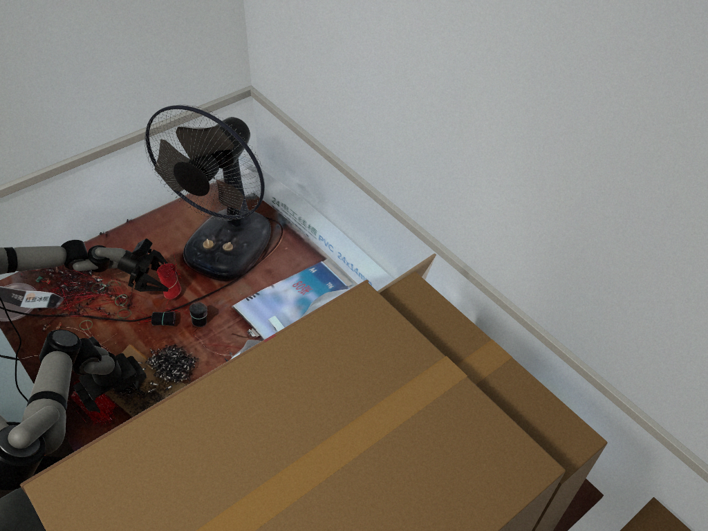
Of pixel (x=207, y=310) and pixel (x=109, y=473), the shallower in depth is pixel (x=109, y=473).
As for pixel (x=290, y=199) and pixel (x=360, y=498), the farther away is pixel (x=290, y=199).
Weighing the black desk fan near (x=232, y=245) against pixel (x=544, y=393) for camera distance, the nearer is pixel (x=544, y=393).
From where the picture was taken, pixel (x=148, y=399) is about 6ft away.
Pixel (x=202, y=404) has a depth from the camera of 4ft.
